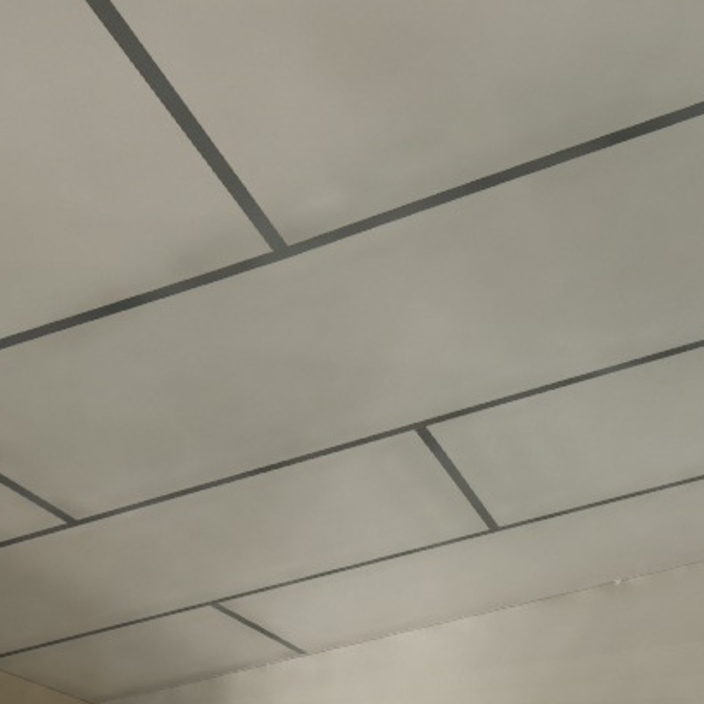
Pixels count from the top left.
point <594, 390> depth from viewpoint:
0.11 m
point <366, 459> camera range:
0.12 m
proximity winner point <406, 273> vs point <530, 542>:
point <406, 273>
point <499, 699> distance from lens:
0.16 m
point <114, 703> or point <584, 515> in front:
point <584, 515>
